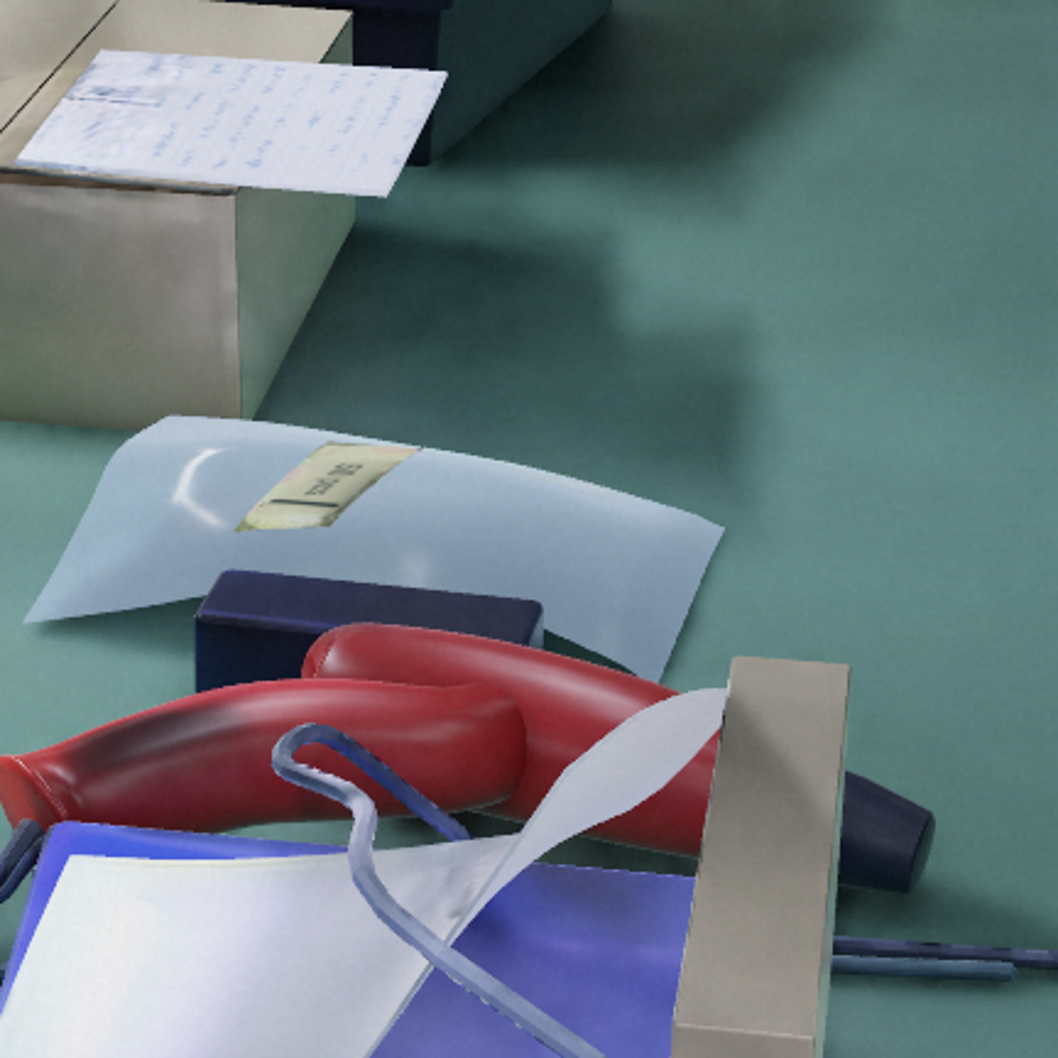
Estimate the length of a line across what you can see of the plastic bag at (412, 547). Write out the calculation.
Actual size: about 28.8 cm
Endpoints: (83, 517), (702, 574)
Size in pixels = sqrt((702 - 83)^2 + (574 - 517)^2) = 622 px
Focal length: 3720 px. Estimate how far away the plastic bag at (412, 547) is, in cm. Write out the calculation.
Distance = focal length * actual size / size in pixels = 3720 * 28.8 / 622 = 172.2 cm
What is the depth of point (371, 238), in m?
2.143
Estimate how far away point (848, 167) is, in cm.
224.1
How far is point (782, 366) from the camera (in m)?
1.953
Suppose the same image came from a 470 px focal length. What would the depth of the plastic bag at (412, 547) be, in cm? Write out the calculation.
Distance = focal length * actual size / size in pixels = 470 * 28.8 / 622 = 21.8 cm
